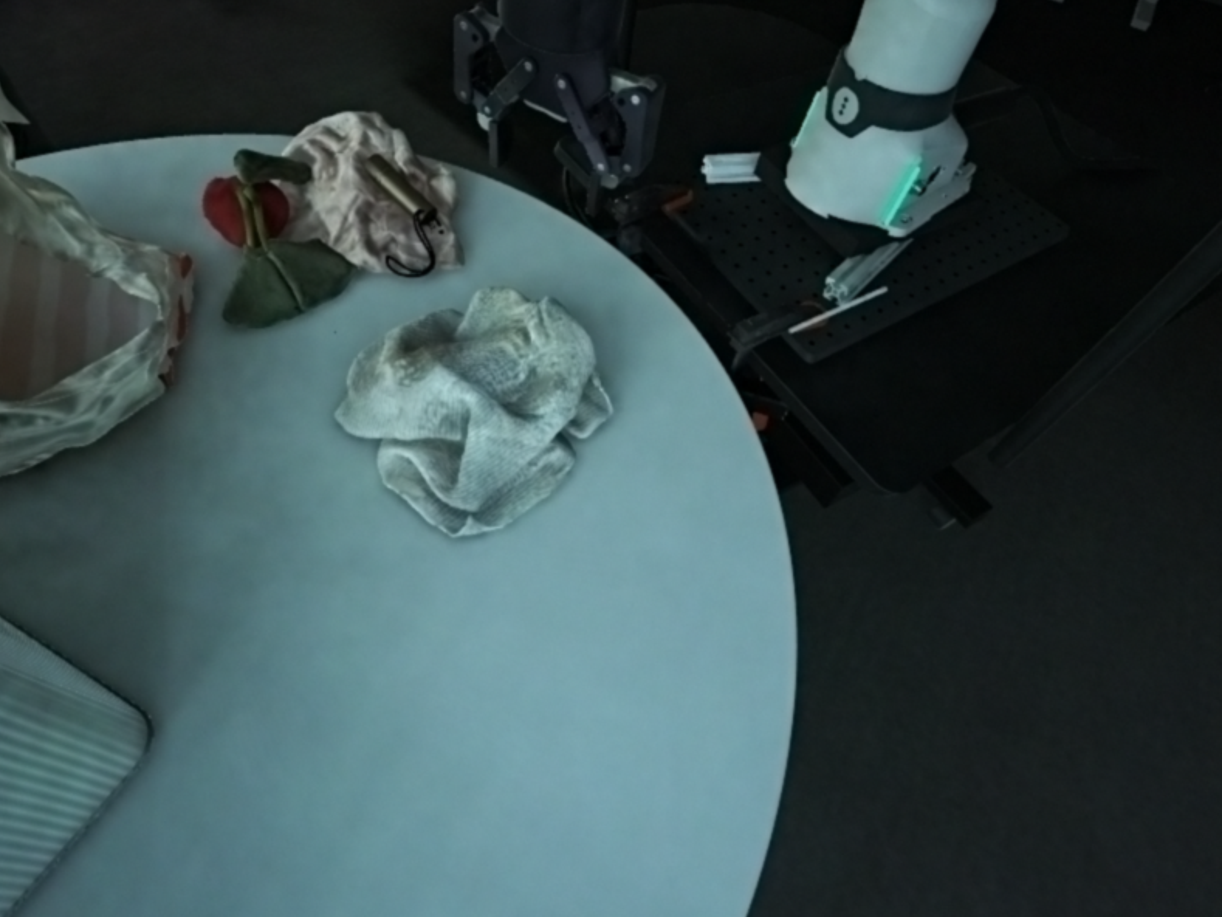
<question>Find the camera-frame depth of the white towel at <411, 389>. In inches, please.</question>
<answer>21.6 inches</answer>
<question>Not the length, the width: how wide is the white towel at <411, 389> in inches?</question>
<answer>8.2 inches</answer>
